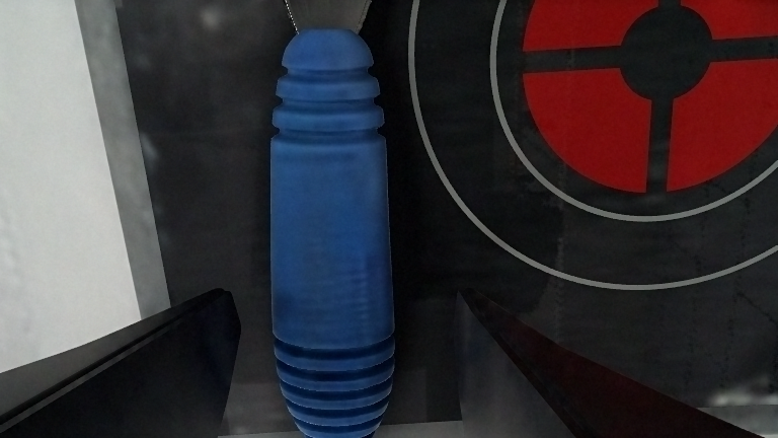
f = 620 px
Distance from the claw tips to the utensil is estimated at 1 inch.
Distance from the claw tips to the surface at (312, 24) is estimated at 2 inches.
Distance from the claw tips to the surface at (432, 210) is estimated at 1 inch.
Distance from the claw tips to the surface at (267, 213) is estimated at 1 inch.
